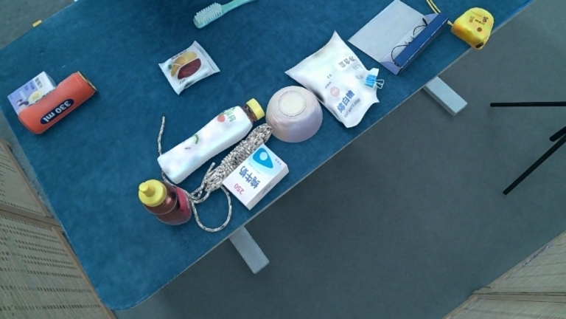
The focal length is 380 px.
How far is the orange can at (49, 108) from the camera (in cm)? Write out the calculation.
Physical span ≈ 15.4 cm
Endpoints: (25, 126), (88, 80)
Apparent span = √((88 − 25)² + (126 − 80)²) = 78 px
Distance from the camera = focal length × physical span / apparent span = 380 × 15.4 / 78 = 75.0 cm
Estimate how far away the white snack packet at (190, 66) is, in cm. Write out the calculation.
Physical span ≈ 10.2 cm
Endpoints: (168, 80), (208, 55)
Apparent span = √((208 − 168)² + (80 − 55)²) = 47 px
Distance from the camera = focal length × physical span / apparent span = 380 × 10.2 / 47 = 82.5 cm
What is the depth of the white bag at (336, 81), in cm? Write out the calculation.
Physical span ≈ 11.8 cm
Endpoints: (319, 101), (357, 57)
Apparent span = √((357 − 319)² + (101 − 57)²) = 58 px
Distance from the camera = focal length × physical span / apparent span = 380 × 11.8 / 58 = 77.3 cm
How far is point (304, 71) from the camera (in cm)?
77.4
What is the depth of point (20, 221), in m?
1.289
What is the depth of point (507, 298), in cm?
104.1
